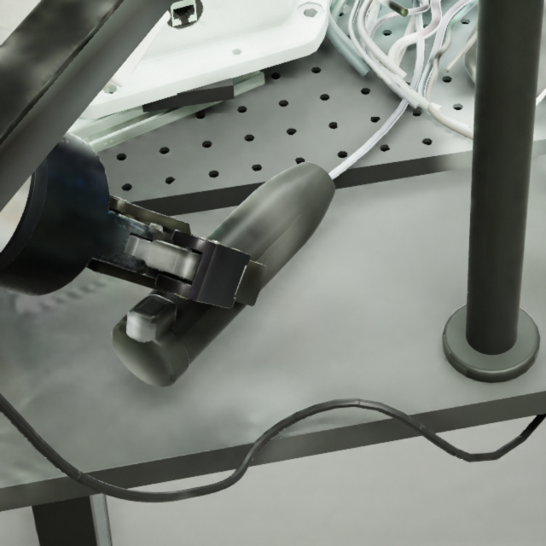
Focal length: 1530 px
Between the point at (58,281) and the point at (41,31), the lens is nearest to the point at (41,31).
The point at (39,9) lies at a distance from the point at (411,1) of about 0.61 meters.
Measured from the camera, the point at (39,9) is 0.40 meters away.
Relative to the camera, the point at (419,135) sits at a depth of 0.90 meters.
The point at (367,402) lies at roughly 0.75 meters from the camera.
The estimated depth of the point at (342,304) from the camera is 0.84 meters.
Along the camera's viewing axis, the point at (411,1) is 0.98 meters out.
